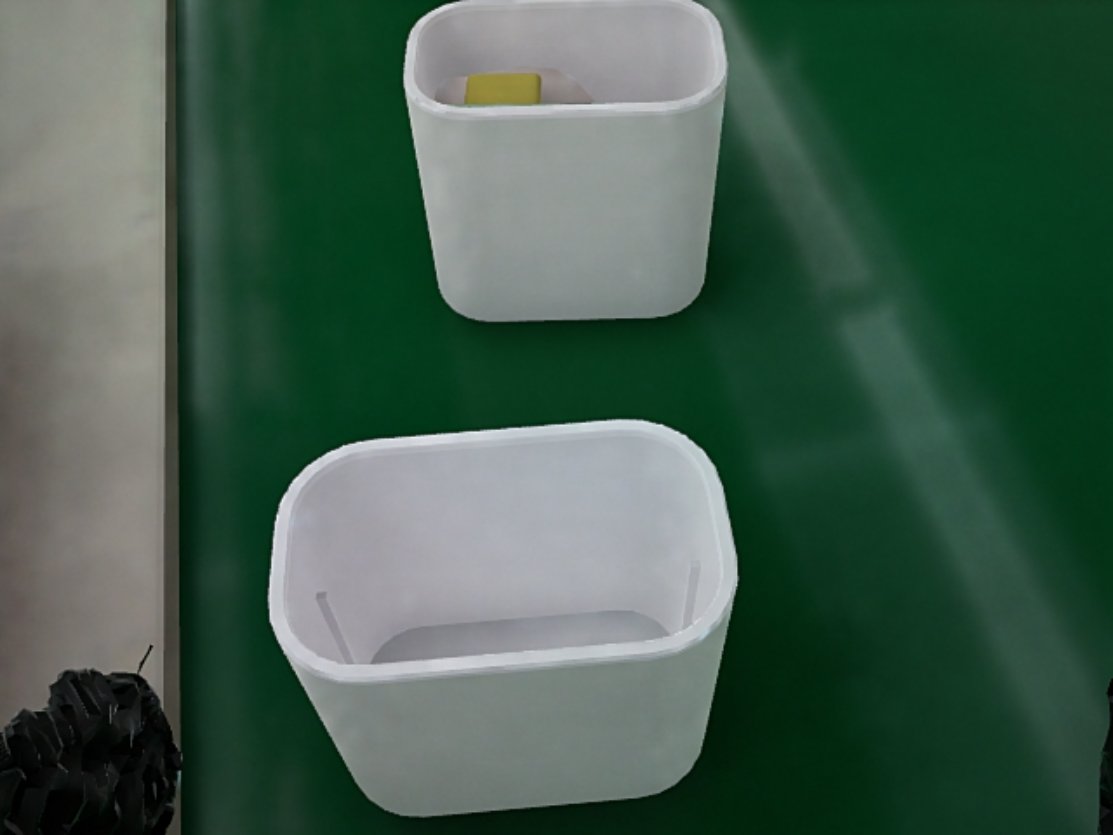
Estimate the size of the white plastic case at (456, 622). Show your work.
Physical size: about 4.2 cm
Endpoints: (276, 638), (733, 600)
Size in pixels = sqrt((733 - 276)^2 + (638 - 600)^2) = 459 px
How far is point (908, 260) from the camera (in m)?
0.185
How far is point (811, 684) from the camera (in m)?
0.141
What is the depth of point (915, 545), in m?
0.153
